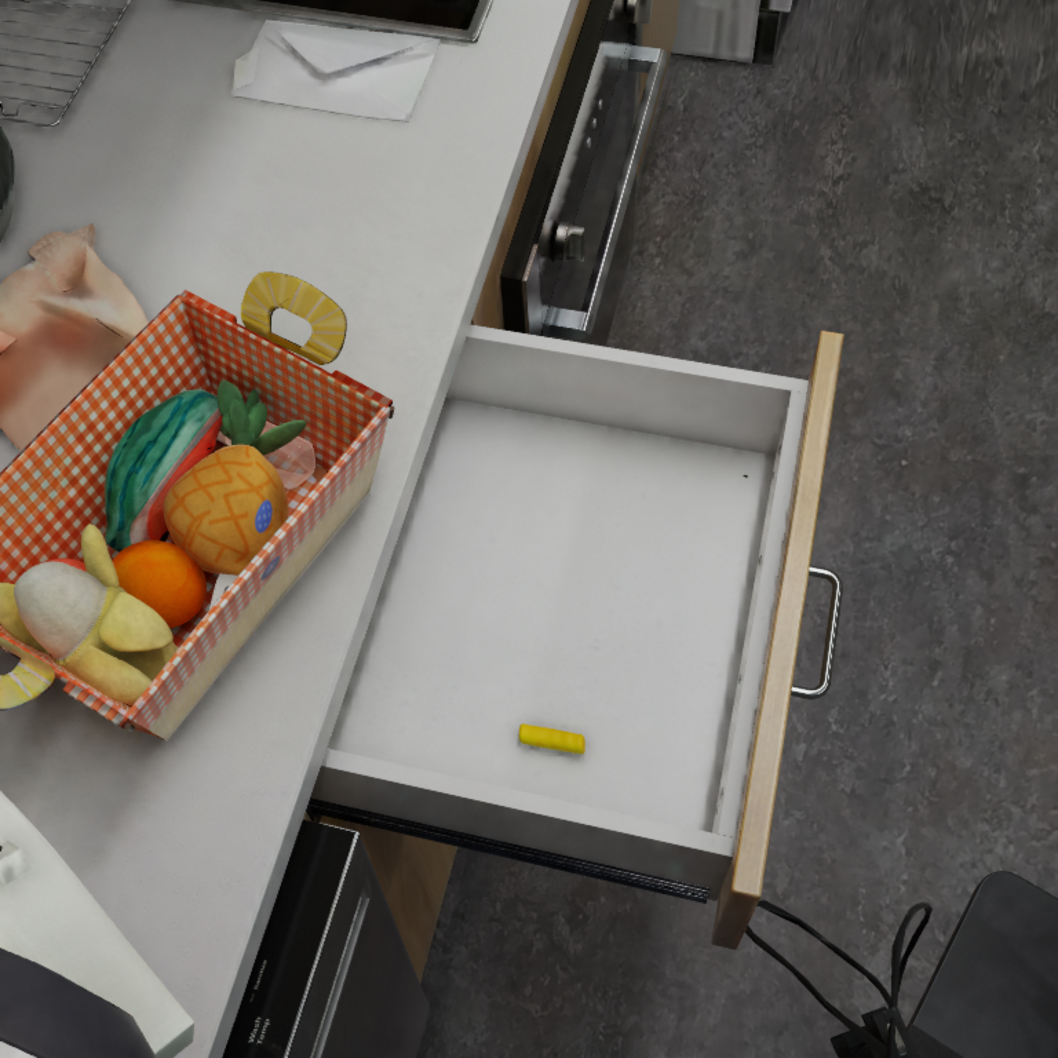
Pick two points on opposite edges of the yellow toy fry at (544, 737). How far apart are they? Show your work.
Physical size: about 5.1 cm
Edges: (519, 733), (585, 744)
Size in pixels = sqrt((585 - 519)^2 + (744 - 733)^2) = 67 px
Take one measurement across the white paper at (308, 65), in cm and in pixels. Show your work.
Physical size: about 16.7 cm
Edges: (240, 57), (425, 81)
Size in pixels = sqrt((425 - 240)^2 + (81 - 57)^2) = 187 px
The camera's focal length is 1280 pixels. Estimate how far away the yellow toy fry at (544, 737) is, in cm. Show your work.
Depth = focal length * physical size / size in pixels = 1280 * 5.1 / 67 = 97.4 cm
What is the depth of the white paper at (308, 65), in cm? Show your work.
Depth = focal length * physical size / size in pixels = 1280 * 16.7 / 187 = 114.3 cm
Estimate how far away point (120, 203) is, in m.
1.05
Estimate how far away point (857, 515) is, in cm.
188.6
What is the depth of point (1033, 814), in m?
1.65
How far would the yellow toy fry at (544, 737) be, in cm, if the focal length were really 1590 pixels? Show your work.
Depth = focal length * physical size / size in pixels = 1590 * 5.1 / 67 = 121.0 cm
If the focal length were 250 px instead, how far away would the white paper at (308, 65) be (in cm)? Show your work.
Depth = focal length * physical size / size in pixels = 250 * 16.7 / 187 = 22.3 cm
